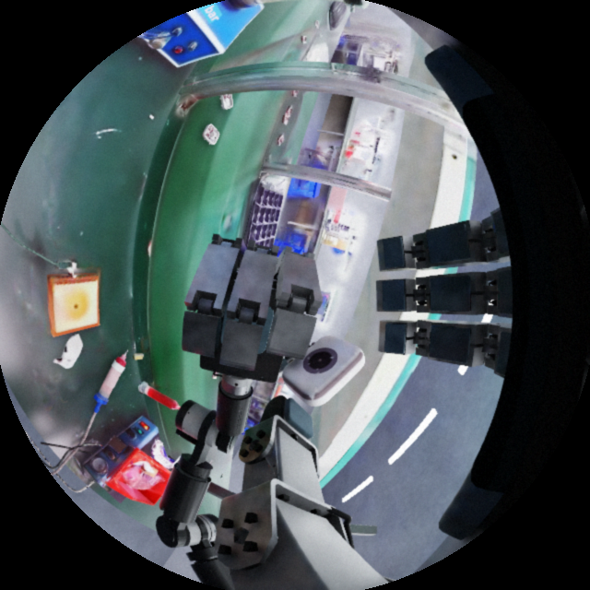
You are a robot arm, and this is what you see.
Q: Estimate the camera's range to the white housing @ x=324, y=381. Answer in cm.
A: 11.5
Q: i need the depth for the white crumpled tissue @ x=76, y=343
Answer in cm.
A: 21.6
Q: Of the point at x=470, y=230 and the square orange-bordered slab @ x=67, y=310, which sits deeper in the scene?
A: square orange-bordered slab @ x=67, y=310
